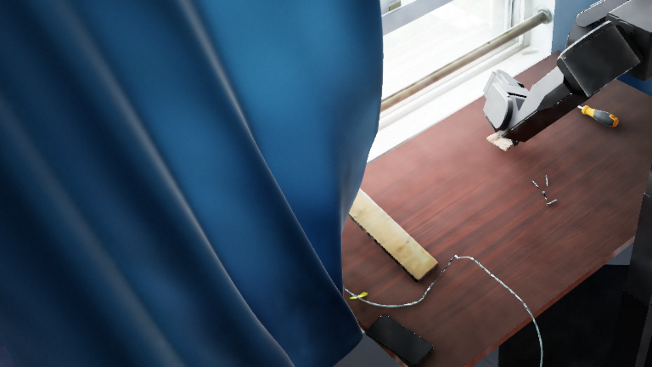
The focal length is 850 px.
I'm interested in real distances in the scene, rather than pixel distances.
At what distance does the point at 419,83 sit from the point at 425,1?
9.32 inches

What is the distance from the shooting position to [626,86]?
2623 mm

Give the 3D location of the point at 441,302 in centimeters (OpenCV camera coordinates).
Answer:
(28.3, 29.0, 207.1)

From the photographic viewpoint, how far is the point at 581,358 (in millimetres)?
2485

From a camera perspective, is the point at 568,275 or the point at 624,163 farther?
the point at 624,163

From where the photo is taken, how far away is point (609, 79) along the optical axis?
1654 mm

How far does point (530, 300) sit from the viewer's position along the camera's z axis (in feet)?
6.717

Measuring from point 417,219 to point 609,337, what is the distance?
73.9 cm

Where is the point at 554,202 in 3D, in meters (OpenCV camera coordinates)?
(0.617, 0.051, 2.283)

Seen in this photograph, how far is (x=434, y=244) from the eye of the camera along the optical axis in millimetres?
2216

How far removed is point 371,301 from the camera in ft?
6.877

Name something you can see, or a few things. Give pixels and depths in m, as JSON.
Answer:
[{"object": "long rounded rod", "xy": [388, 101], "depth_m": 2.436}, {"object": "light wooden plank", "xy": [401, 244], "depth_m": 2.165}]

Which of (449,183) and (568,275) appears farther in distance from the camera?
(449,183)

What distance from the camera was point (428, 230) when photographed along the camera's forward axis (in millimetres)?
2254

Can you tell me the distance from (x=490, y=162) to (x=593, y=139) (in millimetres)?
314

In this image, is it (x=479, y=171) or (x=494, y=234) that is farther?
(x=479, y=171)

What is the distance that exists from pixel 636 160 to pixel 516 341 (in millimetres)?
643

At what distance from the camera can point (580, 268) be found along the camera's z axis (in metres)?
2.106
